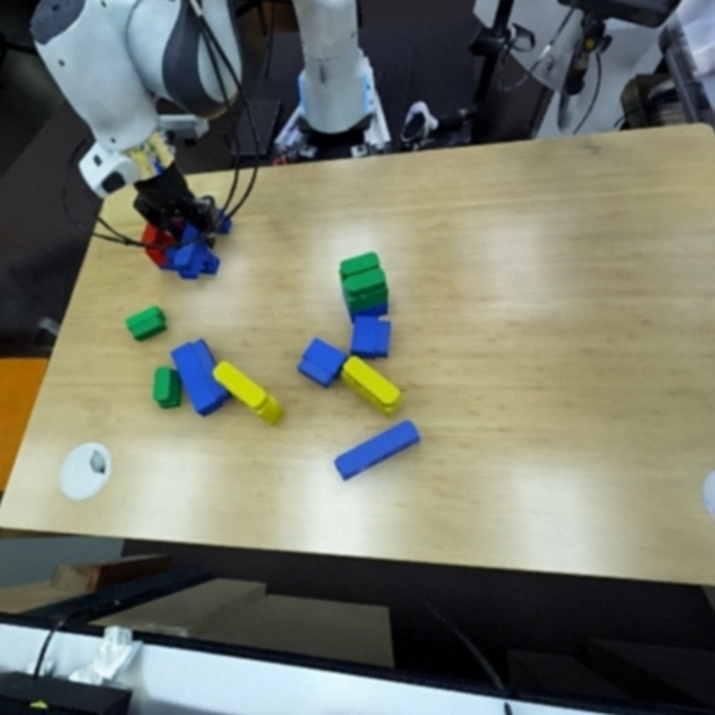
Please determine how far apart the tall yellow block at [265, 405] and the blue long block at [384, 441] are. In centimetres, please.
Answer: 17.5 cm
Depth estimate for the tall yellow block at [265, 405], please. In centimetres, please.
Answer: 52.5 cm
Camera-to-point [156, 174] range (centimetres)?
Answer: 51.0 cm
